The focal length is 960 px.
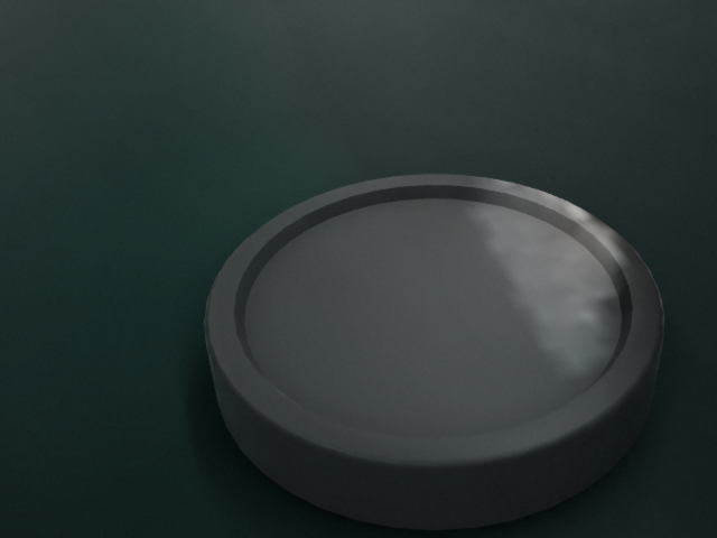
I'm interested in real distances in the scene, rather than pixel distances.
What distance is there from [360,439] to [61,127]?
20.0 centimetres

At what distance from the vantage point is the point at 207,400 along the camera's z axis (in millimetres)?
225

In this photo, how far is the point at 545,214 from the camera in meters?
0.245

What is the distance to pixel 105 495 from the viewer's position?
204 mm

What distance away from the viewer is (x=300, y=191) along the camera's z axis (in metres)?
0.295

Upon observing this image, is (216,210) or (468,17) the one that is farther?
(468,17)

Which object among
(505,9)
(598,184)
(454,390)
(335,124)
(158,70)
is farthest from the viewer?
(505,9)

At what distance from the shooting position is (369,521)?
193mm

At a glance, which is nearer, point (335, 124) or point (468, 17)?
point (335, 124)

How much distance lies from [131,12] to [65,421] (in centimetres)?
24.3

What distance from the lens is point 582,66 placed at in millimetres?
351

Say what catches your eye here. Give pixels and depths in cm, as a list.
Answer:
- round lid [517,387]: 19.9 cm

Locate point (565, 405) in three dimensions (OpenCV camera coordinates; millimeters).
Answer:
(42, 27, 194)

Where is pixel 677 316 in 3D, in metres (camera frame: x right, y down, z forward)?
(0.079, 0.012, 0.239)

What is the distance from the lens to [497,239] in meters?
0.240

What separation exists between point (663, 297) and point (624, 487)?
64mm

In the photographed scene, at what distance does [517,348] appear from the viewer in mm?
209

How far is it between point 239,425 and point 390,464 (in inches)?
1.53
